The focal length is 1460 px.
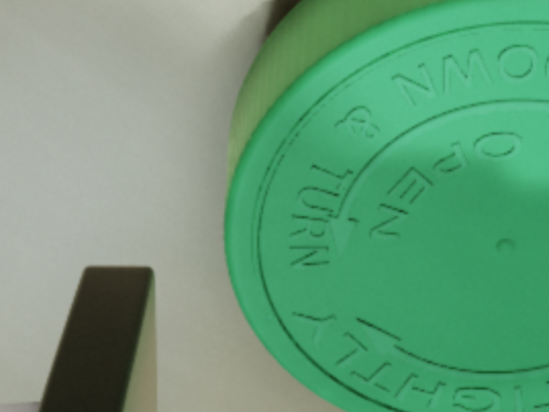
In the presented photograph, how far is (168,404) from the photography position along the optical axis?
0.732ft

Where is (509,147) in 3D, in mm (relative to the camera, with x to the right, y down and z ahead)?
(28, -7, 172)

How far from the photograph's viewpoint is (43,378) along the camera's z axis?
220mm

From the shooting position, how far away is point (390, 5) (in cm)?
16.5

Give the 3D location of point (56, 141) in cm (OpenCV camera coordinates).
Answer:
(-2.9, -0.9, 19.5)

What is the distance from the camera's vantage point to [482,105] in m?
0.168

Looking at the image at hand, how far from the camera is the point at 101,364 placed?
13.1 cm

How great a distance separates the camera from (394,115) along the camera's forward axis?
0.557 ft

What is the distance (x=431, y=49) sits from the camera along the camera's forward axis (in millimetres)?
164

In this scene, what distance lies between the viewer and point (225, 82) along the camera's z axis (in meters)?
0.189

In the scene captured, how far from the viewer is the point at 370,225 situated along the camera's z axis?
17.9cm
